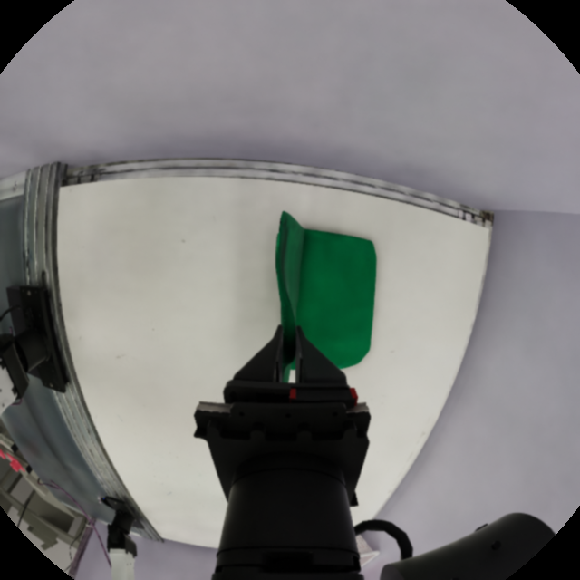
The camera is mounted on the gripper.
Give the depth of the spot at x=306, y=225 relative to the camera.
A: 3.6 inches B: 11.6 inches C: 6.4 inches
-> B
distance from the spot at x=390, y=349 to the spot at x=392, y=306?
A: 7.0 inches B: 4.3 inches C: 1.7 inches D: 2.7 inches
-> D
Which is closer to the camera if you compare the spot at x=368, y=387 and the spot at x=286, y=220?
A: the spot at x=286, y=220 B: the spot at x=368, y=387
-> A
